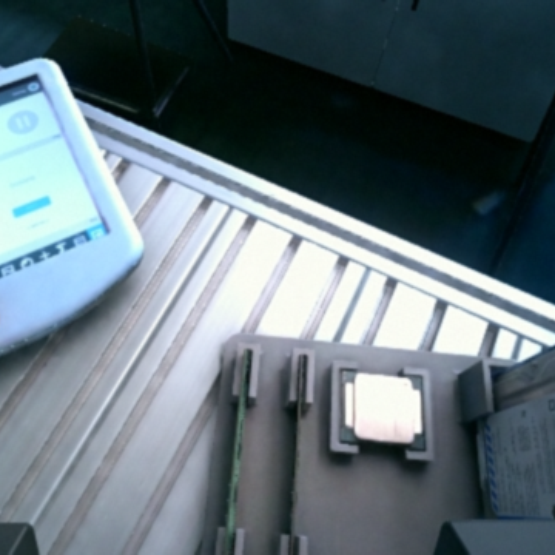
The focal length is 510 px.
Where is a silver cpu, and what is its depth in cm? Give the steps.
Position in the image: (370, 417)
Edges: (340, 405), (422, 413)
Span in the image = √((422 - 340)² + (413 - 405)²) = 82 px
Actual span ≈ 5.2 cm
Depth = focal length × actual span / span in the image = 510 × 5.2 / 82 = 32.3 cm
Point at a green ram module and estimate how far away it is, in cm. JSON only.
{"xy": [244, 375], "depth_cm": 32.9}
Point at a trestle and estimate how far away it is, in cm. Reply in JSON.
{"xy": [532, 171], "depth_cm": 104.4}
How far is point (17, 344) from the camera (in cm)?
33.3
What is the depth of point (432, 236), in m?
1.370
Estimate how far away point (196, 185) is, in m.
0.426
